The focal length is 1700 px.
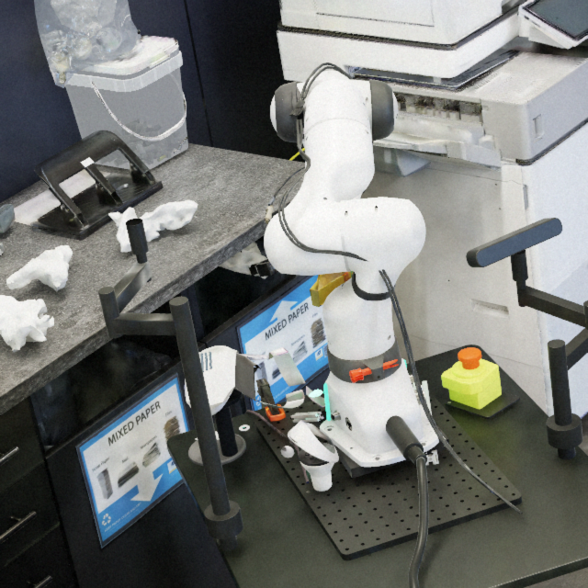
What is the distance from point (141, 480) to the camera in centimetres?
332.6

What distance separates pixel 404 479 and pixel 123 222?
0.978 metres

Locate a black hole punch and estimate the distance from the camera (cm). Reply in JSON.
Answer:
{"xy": [90, 201], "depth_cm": 362.6}

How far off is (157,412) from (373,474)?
0.697 m

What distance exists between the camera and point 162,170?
3.767 metres

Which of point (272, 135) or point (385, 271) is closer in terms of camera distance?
point (385, 271)

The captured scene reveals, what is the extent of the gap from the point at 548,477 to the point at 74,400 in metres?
1.325

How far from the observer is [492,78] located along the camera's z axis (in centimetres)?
381.9

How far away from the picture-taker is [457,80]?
380.3 centimetres

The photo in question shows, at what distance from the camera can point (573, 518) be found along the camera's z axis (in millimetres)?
2592

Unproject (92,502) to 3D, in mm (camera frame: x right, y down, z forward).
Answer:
(-382, 395, 3226)

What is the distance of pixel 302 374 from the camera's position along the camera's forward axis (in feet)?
12.080

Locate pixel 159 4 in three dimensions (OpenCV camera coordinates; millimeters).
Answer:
(-318, -686, 4025)

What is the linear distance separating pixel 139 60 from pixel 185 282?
62.4cm

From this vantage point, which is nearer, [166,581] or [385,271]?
[385,271]

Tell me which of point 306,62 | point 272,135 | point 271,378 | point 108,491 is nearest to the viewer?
point 108,491

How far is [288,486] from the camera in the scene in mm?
2783

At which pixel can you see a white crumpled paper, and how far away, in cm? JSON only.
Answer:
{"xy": [51, 274], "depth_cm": 324.2}

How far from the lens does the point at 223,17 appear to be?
4213 mm
